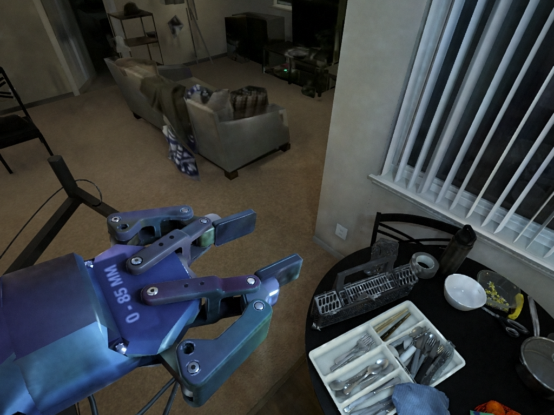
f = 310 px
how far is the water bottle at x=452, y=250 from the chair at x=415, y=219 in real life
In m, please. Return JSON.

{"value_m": 0.28}

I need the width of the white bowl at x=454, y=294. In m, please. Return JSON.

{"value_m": 0.16}

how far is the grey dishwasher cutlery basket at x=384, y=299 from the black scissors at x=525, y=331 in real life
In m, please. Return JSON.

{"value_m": 0.57}

